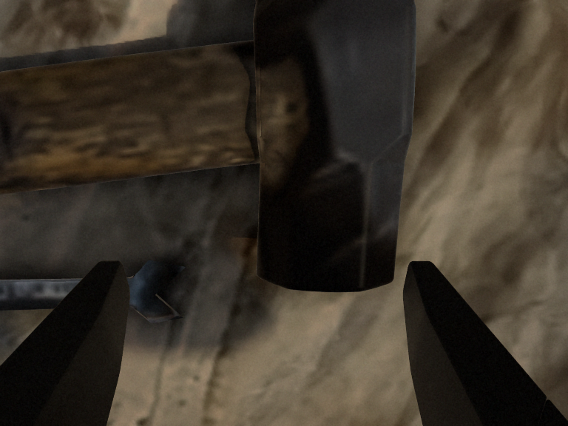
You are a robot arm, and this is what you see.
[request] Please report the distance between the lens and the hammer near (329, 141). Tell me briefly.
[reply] The hammer near (329, 141) sits about 5.4 inches away.
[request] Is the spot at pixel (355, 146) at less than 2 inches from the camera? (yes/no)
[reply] No.
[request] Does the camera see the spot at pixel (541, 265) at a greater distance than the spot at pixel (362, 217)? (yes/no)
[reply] Yes.
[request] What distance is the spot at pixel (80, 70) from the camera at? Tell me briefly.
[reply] About 5.7 inches.
